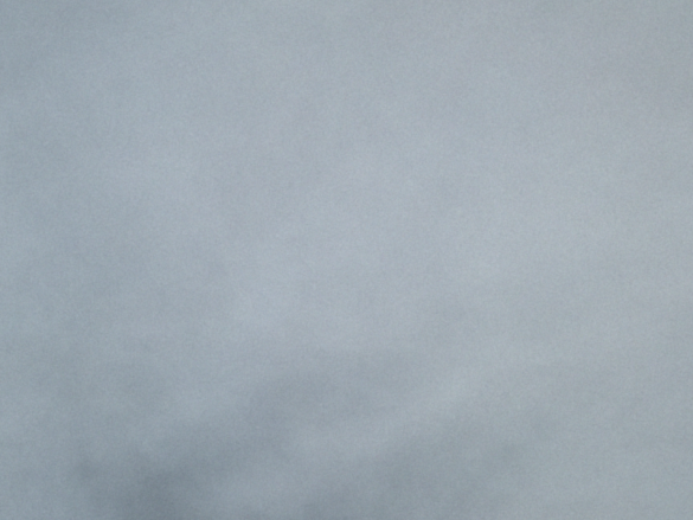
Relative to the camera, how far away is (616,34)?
0.140m

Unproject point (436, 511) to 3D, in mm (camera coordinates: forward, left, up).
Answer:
(134, -21, -60)

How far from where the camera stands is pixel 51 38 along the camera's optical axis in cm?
13.0

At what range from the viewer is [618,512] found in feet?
0.447

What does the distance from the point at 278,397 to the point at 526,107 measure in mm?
87

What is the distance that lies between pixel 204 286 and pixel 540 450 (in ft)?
0.285

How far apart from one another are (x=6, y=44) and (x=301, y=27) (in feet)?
0.221

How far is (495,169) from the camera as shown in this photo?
0.450ft

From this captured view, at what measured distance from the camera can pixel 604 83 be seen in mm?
140

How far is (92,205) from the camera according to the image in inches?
5.11

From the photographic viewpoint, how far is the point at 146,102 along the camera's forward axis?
132 millimetres

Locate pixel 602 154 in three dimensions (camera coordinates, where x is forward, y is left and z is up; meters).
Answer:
(0.139, -0.057, 0.023)

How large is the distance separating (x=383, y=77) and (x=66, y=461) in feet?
0.378

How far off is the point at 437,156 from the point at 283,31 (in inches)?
1.79

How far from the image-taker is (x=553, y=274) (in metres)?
0.137

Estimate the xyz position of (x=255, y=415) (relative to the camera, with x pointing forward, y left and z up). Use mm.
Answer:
(130, 22, -36)

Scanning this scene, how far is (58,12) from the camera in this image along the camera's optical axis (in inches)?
5.13

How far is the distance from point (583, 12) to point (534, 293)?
0.064 m
